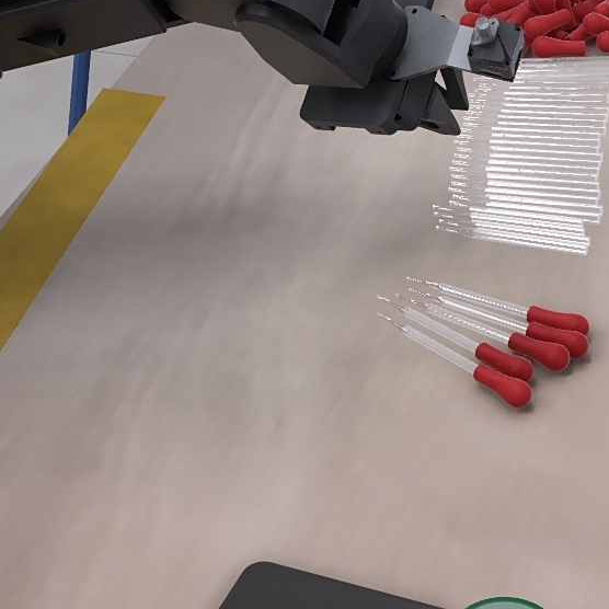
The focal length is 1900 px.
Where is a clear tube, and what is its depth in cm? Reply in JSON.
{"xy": [518, 118], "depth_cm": 127.3}
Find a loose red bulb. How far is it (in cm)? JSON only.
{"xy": [539, 29], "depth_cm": 134.1}
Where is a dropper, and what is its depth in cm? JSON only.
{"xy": [495, 303], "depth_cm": 111.3}
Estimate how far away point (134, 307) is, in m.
1.136
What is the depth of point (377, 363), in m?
1.085
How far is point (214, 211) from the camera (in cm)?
121.3
